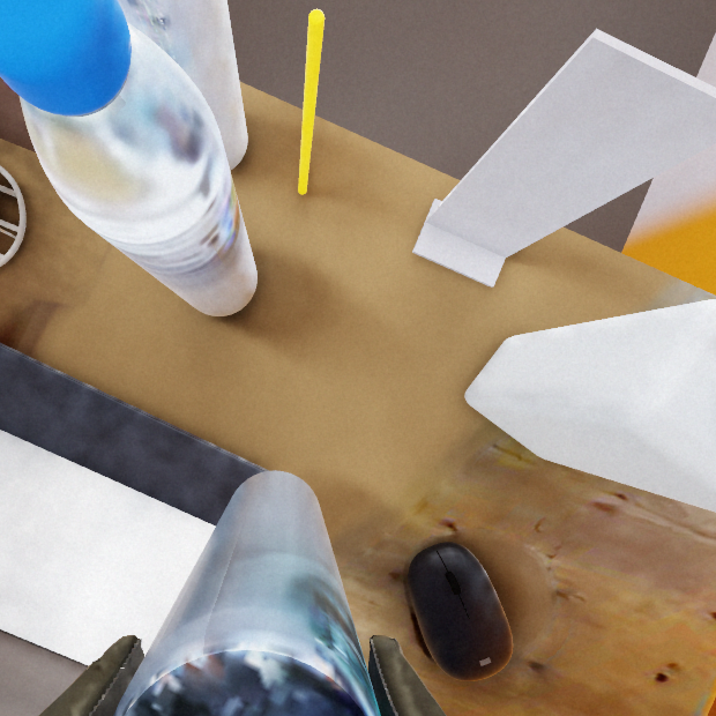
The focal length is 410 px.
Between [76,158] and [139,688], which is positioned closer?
[139,688]

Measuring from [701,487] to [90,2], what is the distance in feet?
0.783

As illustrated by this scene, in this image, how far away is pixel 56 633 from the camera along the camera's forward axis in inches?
6.34

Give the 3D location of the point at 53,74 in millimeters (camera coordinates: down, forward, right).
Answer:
(-53, 74, -59)

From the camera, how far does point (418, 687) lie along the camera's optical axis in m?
0.062

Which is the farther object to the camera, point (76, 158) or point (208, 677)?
point (76, 158)

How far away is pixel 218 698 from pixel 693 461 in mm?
182

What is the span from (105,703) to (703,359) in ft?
0.669

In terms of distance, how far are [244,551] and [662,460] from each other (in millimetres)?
169

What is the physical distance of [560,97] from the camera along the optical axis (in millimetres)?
184

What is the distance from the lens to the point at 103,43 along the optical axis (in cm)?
7.7

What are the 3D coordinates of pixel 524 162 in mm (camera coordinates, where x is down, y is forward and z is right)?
(-90, 223, 74)

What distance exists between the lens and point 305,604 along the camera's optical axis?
6.9cm

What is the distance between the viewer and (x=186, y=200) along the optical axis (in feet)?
0.388

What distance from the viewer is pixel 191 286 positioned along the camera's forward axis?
0.615 feet

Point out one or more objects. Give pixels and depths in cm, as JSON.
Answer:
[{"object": "dark-topped cylinder", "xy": [288, 529], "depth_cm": 10.5}, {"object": "white sign stand", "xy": [574, 140], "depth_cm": 20.1}, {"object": "white pump bottle", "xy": [666, 397], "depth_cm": 16.6}]

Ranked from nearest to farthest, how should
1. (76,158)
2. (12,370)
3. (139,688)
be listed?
(139,688) → (76,158) → (12,370)

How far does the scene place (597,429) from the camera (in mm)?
191
